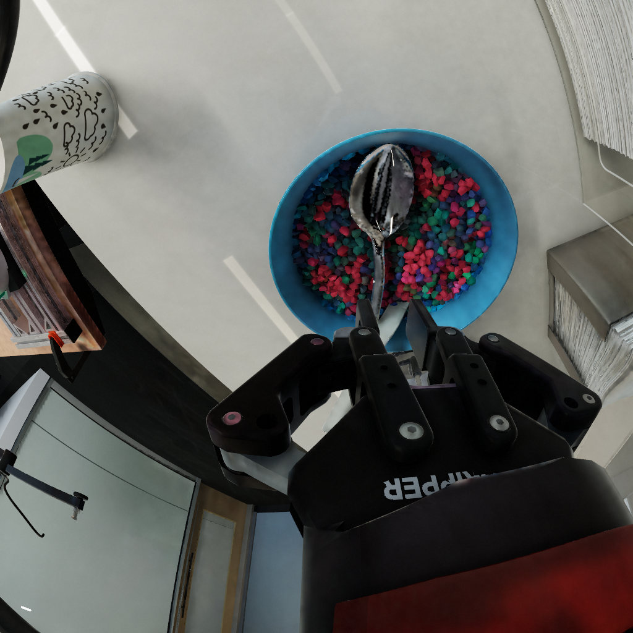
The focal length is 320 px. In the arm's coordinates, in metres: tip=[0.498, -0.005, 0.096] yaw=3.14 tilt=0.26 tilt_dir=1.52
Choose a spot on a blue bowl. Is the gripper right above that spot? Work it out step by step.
Blue bowl: at (497, 261)
Going straight down, the gripper lands at: (374, 255)
Offset right in the image ≈ 0.096 m
Offset up in the image ≈ 0.004 m
Image right, in the arm's axes = (cos(yaw), sin(yaw)) = (cos(3.14), sin(3.14)) = (-1.000, 0.002)
Image up, in the arm's axes = (-sin(yaw), cos(yaw)) = (-0.002, -1.000)
Move = offset right · image right + offset up · image up = 0.096 · (-1.000, 0.002) + 0.004 · (-0.002, -1.000) = (-0.096, -0.004) m
Target = tip + move = (0.498, -0.005) + (-0.096, -0.004) = (0.402, -0.009) m
Length of the move = √((-0.096)² + (-0.004)²) = 0.096 m
Lined up (within 0.02 m)? 0.096 ≥ 0.02, so no
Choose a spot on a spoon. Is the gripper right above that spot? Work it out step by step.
Spoon: at (392, 190)
Going straight down, the gripper lands at: (374, 255)
Offset right in the image ≈ 0.010 m
Offset up in the image ≈ 0.045 m
Image right, in the arm's axes = (cos(yaw), sin(yaw)) = (cos(3.14), sin(3.14)) = (-1.000, 0.002)
Image up, in the arm's axes = (-sin(yaw), cos(yaw)) = (-0.002, -1.000)
Move = offset right · image right + offset up · image up = 0.010 · (-1.000, 0.002) + 0.045 · (-0.002, -1.000) = (-0.010, -0.045) m
Target = tip + move = (0.498, -0.005) + (-0.010, -0.045) = (0.488, -0.050) m
Length of the move = √((-0.010)² + (-0.045)²) = 0.046 m
Lined up (within 0.02 m)? 0.046 ≥ 0.02, so no
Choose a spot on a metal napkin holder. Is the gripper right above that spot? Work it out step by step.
Metal napkin holder: at (606, 288)
Going straight down, the gripper lands at: (374, 255)
Offset right in the image ≈ 0.208 m
Offset up in the image ≈ 0.001 m
Image right, in the arm's axes = (cos(yaw), sin(yaw)) = (cos(3.14), sin(3.14)) = (-1.000, 0.002)
Image up, in the arm's axes = (-sin(yaw), cos(yaw)) = (-0.002, -1.000)
Move = offset right · image right + offset up · image up = 0.208 · (-1.000, 0.002) + 0.001 · (-0.002, -1.000) = (-0.208, -0.001) m
Target = tip + move = (0.498, -0.005) + (-0.208, -0.001) = (0.290, -0.006) m
Length of the move = √((-0.208)² + (-0.001)²) = 0.208 m
Lined up (within 0.02 m)? 0.208 ≥ 0.02, so no
